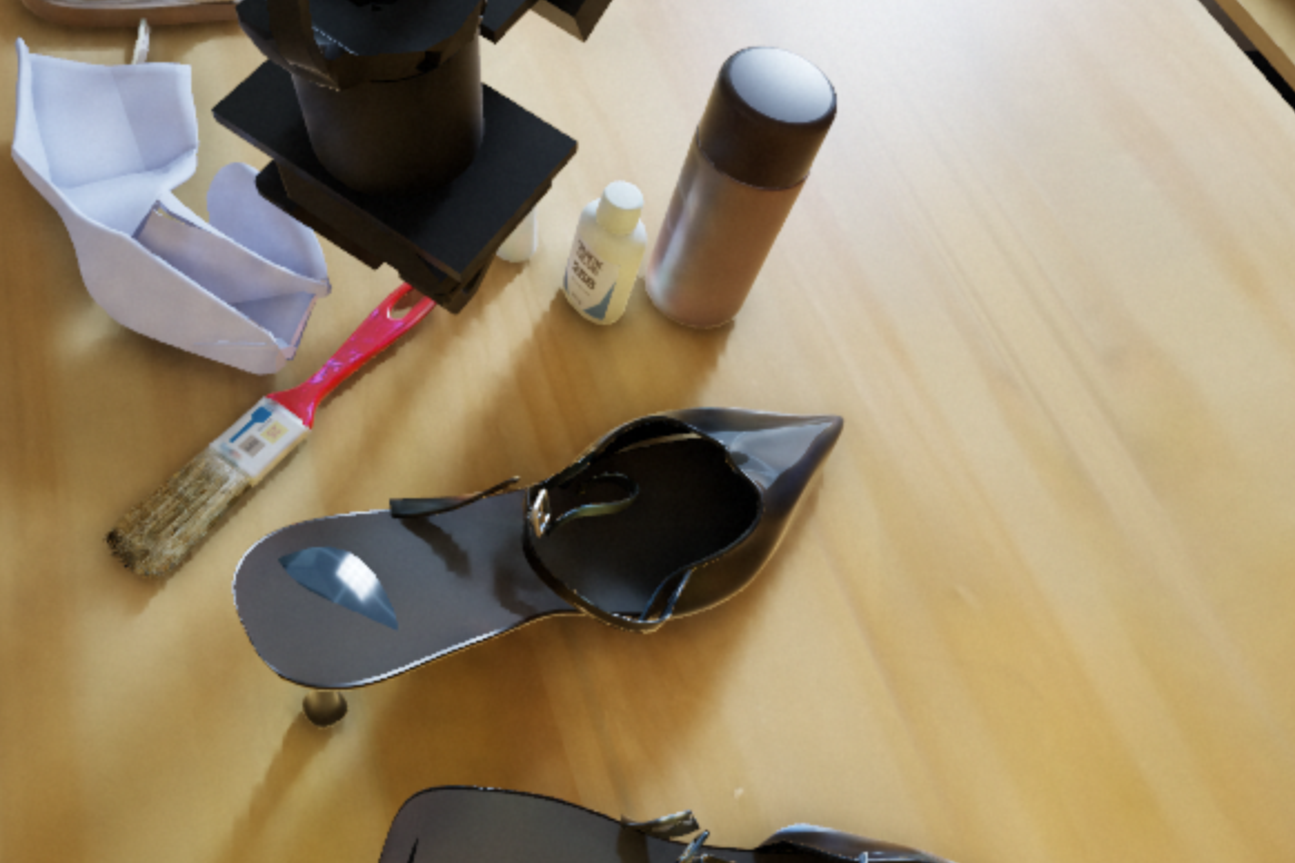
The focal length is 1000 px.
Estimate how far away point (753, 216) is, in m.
0.40
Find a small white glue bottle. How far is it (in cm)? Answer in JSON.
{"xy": [597, 268], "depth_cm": 42.6}
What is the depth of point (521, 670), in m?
0.37
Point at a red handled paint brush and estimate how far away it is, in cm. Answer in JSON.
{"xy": [252, 439], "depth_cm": 38.2}
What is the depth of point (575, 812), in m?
0.28
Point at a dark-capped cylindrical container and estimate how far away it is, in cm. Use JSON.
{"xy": [730, 241], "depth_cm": 41.5}
